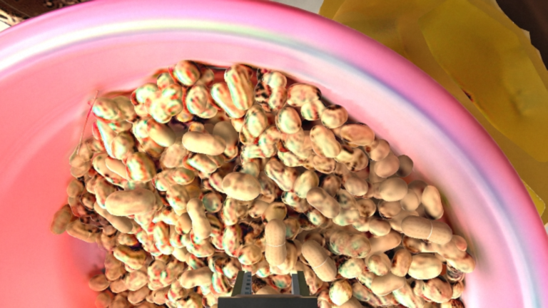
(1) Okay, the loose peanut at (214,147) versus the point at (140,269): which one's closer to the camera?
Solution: loose peanut at (214,147)
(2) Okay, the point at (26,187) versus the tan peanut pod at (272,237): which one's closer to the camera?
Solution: tan peanut pod at (272,237)
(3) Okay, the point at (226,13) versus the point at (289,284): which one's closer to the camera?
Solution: point at (226,13)
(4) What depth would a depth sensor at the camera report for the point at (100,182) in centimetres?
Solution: 26.5
